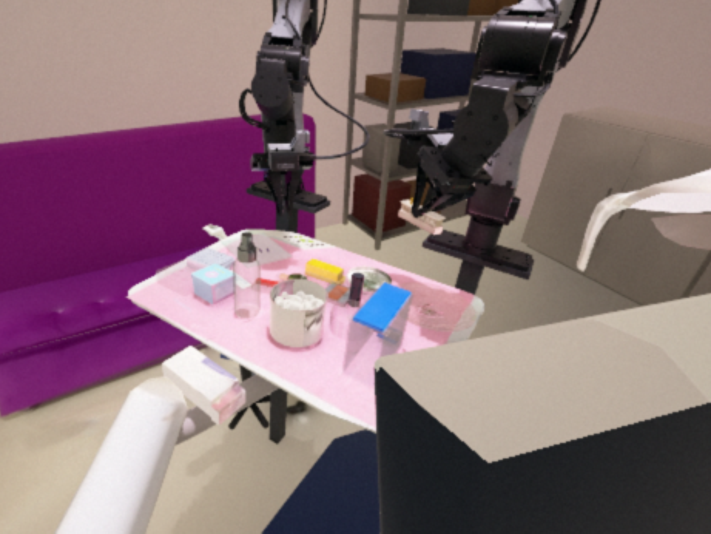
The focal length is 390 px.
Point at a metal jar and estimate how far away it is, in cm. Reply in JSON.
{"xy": [310, 332], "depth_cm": 49.6}
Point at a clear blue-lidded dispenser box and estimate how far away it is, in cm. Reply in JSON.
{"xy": [384, 332], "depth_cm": 41.3}
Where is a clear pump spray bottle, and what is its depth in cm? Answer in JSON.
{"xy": [250, 309], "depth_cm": 53.9}
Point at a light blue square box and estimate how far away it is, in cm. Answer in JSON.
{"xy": [218, 287], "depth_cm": 56.1}
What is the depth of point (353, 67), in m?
2.336
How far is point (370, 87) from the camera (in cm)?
230.9
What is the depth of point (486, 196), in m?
0.714
